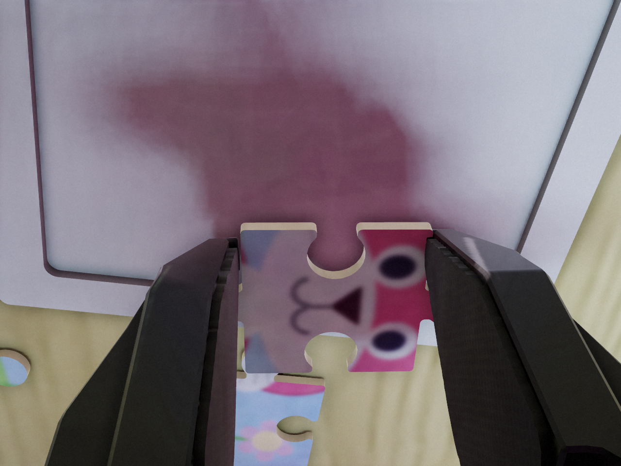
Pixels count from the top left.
Prompt: Point <12, 304> from point <319, 307>, distance in cm? Use a full sentence.
Response: As the crow flies, point <12, 304> to point <319, 307> is 6.5 cm.

Prompt: Point <102, 136> from point <531, 169>, distance in cm? Use a full sentence.
Response: As the crow flies, point <102, 136> to point <531, 169> is 7.7 cm.

Prompt: Point <336, 421> from point <524, 68>, distance in cm? Use a full sentence.
Response: As the crow flies, point <336, 421> to point <524, 68> is 9.4 cm.

